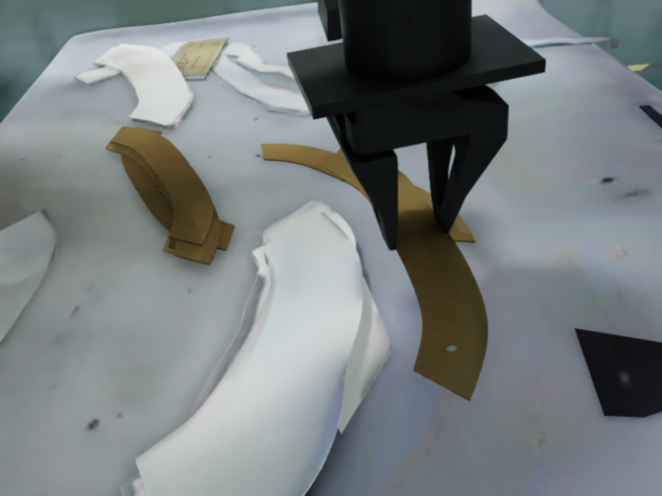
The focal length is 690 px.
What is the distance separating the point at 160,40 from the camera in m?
0.847

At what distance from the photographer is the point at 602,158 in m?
0.514

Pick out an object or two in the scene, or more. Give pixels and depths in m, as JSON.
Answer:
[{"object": "white curved strip", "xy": [154, 104], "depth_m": 0.670}, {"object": "tan curved template", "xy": [446, 280], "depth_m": 0.338}]

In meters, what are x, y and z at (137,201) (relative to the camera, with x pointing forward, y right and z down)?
(0.536, -0.150, -0.036)

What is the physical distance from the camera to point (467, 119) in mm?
304

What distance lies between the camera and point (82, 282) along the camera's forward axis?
1.501 ft

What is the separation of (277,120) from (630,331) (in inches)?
14.53

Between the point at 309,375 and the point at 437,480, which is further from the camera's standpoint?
the point at 309,375

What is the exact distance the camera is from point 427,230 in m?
0.374

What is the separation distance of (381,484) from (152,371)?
5.78 inches

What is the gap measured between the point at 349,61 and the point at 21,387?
25.3 centimetres

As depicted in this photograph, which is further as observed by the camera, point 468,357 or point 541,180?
point 541,180

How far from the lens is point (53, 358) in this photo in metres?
0.400

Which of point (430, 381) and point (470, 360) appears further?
point (430, 381)

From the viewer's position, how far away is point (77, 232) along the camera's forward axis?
509 millimetres

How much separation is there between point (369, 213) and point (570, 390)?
197mm

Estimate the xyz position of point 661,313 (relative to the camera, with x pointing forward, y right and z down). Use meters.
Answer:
(0.378, 0.181, 0.036)

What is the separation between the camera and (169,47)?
81.4 cm
